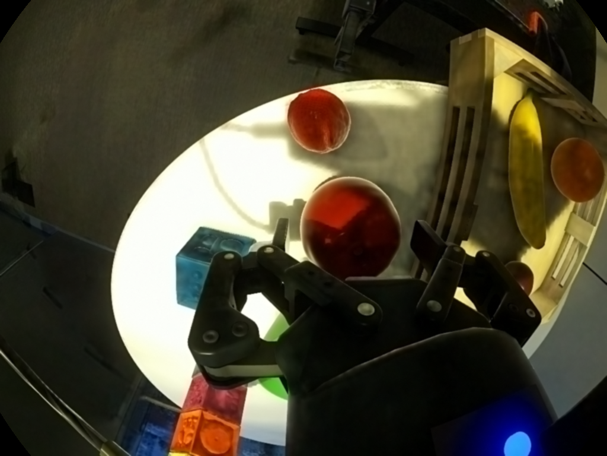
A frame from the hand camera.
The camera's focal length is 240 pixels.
est. distance the banana at x=521, y=179 to the orange at x=568, y=163 (cm) = 7.4
the small red fruit at x=326, y=121 z distance from camera (cm) = 13.2
the spot at pixel x=248, y=75 ↔ the spot at pixel x=319, y=198 distance (cm) = 118.1
nearer item, the spot at pixel x=133, y=320 vs the spot at pixel x=319, y=198 = spot at pixel x=319, y=198
the banana at x=521, y=179 camera distance (cm) = 15.9
